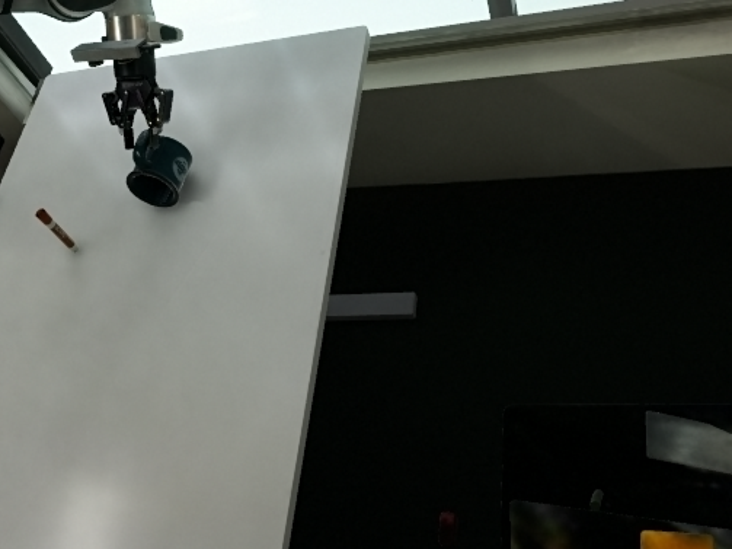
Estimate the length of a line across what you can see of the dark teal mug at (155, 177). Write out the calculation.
Actual span ≈ 13.4 cm
Opposite edges: (147, 203), (169, 137)
Span in pixels = √((169 − 147)² + (203 − 137)²) = 70 px
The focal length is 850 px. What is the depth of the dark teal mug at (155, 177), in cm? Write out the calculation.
Distance = focal length × actual span / span in pixels = 850 × 13.4 / 70 = 162.7 cm
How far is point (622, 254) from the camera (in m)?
2.157
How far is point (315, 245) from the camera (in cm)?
144.5
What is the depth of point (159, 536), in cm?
127.0
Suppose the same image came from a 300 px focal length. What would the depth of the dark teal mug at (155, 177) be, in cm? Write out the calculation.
Distance = focal length × actual span / span in pixels = 300 × 13.4 / 70 = 57.4 cm
